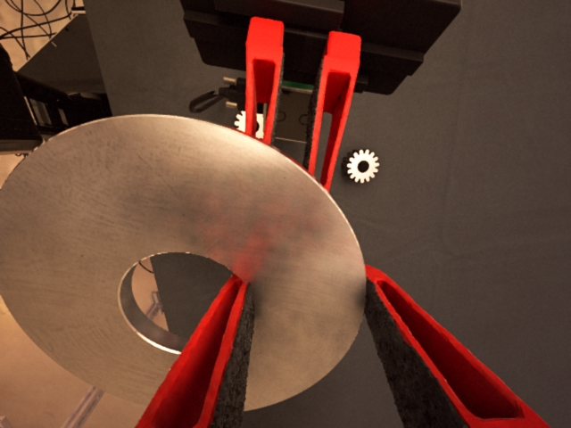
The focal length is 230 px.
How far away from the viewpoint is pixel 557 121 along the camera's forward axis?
1.034ft

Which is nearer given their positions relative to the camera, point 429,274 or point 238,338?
point 238,338

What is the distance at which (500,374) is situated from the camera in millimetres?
455

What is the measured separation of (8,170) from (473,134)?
181.5 centimetres

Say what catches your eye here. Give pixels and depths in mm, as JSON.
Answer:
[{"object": "silver carrier plate", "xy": [84, 260], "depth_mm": 78}]

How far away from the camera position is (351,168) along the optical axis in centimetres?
28.6

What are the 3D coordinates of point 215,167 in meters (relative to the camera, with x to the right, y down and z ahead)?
(-0.021, -0.014, 0.066)

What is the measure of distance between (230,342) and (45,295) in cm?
8.0

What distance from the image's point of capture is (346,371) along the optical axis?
0.420 metres

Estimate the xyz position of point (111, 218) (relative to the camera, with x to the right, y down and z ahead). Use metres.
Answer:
(-0.056, 0.001, 0.072)

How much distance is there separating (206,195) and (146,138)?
2.2cm

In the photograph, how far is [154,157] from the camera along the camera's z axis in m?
0.065

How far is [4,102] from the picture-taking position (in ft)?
1.258

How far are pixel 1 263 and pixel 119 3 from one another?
0.303 m

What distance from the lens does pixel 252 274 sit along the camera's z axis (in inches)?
3.18

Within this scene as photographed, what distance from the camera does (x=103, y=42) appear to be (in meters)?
0.250

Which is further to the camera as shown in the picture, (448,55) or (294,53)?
(448,55)

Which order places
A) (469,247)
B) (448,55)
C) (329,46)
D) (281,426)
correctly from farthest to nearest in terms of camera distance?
(281,426) > (469,247) > (448,55) > (329,46)
